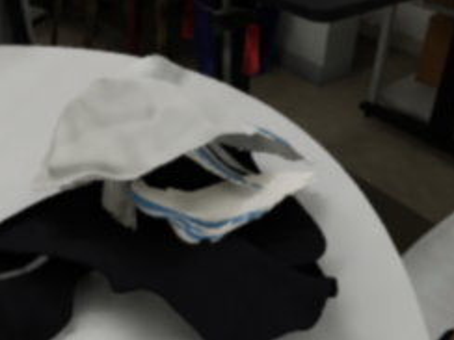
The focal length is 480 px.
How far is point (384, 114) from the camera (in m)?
1.894
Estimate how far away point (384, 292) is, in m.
0.374
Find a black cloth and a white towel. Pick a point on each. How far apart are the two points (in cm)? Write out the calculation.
Black cloth: pixel (242, 277), depth ≈ 32.2 cm
White towel: pixel (147, 130), depth ≈ 34.0 cm
Gap in the image plane ≈ 11.9 cm
Depth gap = 34.0 - 32.2 = 1.8 cm
Distance = sqrt(gap in the image plane^2 + depth gap^2) = sqrt(11.9^2 + 1.8^2) = 12.0 cm
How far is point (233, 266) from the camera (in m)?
0.327
